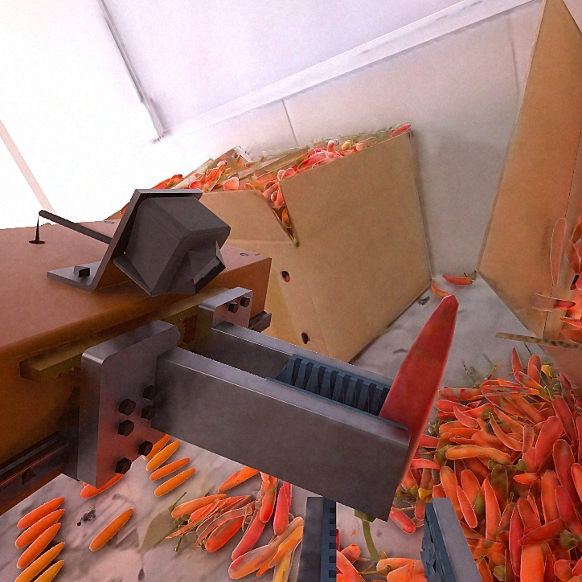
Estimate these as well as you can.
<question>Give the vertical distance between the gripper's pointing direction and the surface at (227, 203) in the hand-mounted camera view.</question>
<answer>7.8 cm up</answer>
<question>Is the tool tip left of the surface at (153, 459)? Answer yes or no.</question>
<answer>No</answer>
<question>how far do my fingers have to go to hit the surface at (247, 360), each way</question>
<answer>4.2 cm to the left, then 5.0 cm up, then 1.7 cm forward</answer>
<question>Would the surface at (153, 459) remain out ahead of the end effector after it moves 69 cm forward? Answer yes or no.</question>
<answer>No</answer>
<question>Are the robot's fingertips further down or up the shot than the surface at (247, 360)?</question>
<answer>Down</answer>
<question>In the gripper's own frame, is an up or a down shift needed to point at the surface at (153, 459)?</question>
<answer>Down</answer>
